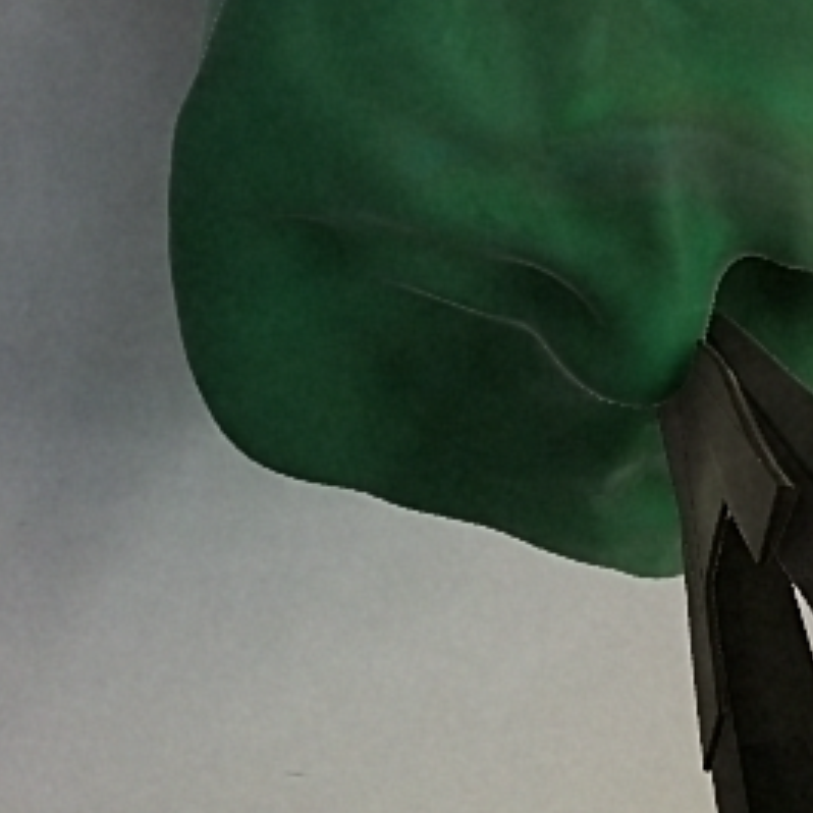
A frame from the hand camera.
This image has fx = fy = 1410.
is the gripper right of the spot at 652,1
no
